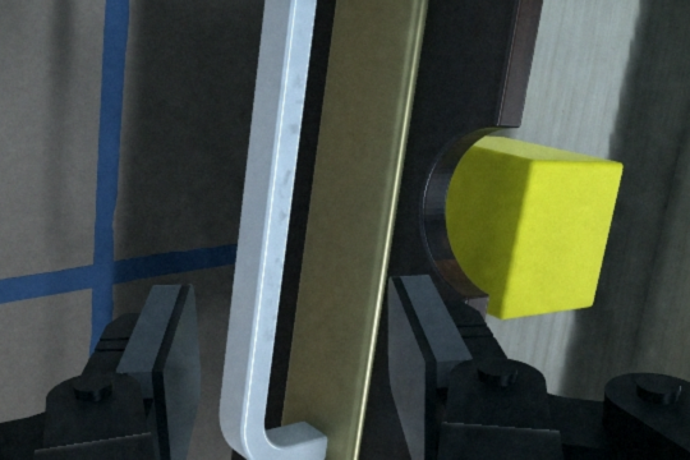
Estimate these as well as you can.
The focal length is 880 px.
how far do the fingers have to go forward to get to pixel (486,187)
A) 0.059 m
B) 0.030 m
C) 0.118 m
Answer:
C
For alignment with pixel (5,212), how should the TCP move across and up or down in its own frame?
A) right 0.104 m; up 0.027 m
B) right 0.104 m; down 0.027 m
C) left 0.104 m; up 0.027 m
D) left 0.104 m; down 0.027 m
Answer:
D
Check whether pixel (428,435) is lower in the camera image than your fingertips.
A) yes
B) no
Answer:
A
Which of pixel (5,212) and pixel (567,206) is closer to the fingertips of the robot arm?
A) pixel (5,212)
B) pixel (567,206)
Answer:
B
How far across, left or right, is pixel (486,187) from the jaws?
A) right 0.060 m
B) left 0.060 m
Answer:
A
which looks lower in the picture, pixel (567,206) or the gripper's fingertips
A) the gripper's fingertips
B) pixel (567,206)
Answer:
A
